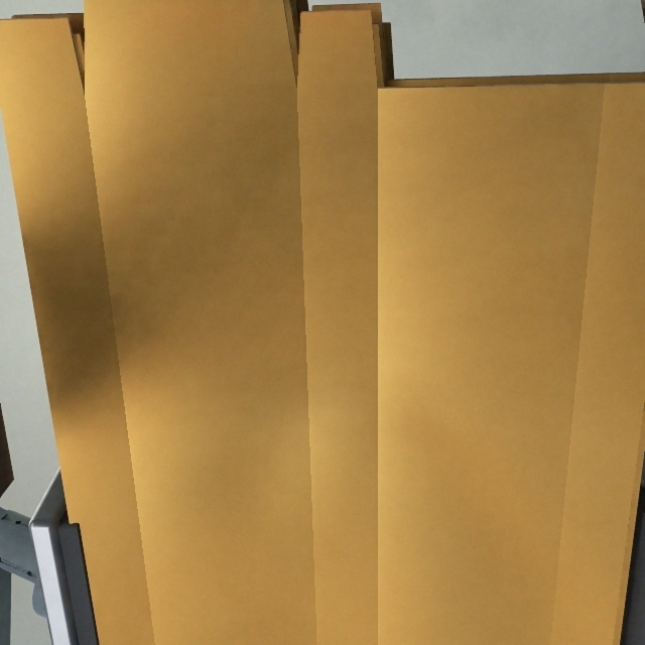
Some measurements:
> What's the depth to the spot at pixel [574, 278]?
roughly 0.099 m
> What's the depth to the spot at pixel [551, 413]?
roughly 0.106 m
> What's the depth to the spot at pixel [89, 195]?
roughly 0.098 m
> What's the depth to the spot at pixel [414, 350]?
roughly 0.106 m
